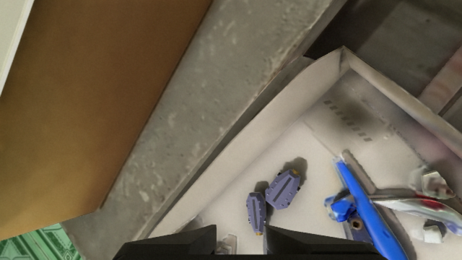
grip width for the off-white angular chunk at <429, 181>: 0.5 inches
the bright blue chunk at <345, 208> physical width: 0.6 inches
